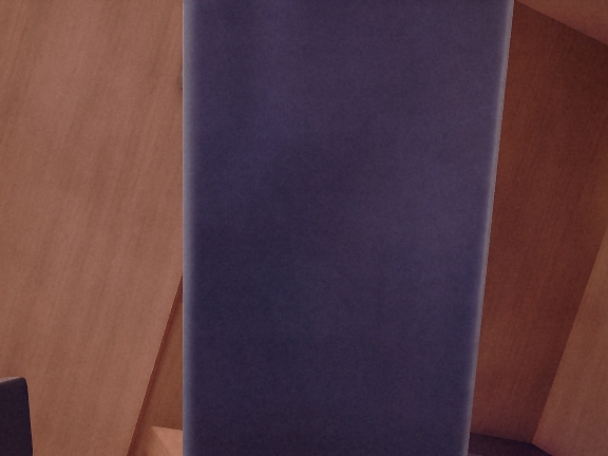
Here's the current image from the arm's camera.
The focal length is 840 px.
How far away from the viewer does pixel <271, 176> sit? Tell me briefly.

The camera is separated from pixel <271, 176> by 9.2 cm.

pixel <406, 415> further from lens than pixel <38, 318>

Nope.

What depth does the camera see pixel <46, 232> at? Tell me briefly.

The z-distance from the camera to pixel <46, 232> is 56.9 cm.

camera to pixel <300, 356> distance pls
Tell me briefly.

The depth of pixel <300, 356> is 9.7 cm.

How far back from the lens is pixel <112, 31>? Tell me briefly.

Measured from the camera, pixel <112, 31> is 56.2 cm away.

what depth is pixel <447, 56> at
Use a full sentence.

As far as I can tell, pixel <447, 56> is 8.9 cm from the camera.

